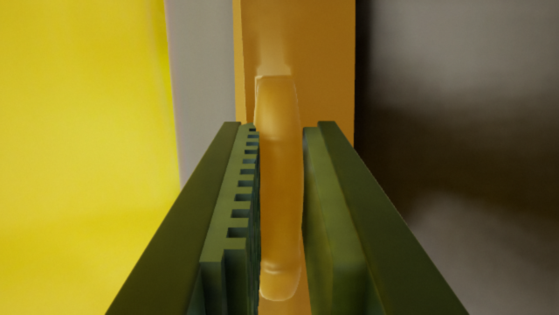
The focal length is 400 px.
Okay, how far behind pixel (x=507, y=52) does pixel (x=411, y=175) sit, in cm?

Approximately 2.1 centimetres.

distance camera pixel (x=437, y=75)
Use cm.

Approximately 9.8 centimetres.

I need to know if pixel (x=435, y=206) is closer than 4 centimetres to the camera. Answer yes or no.

No.

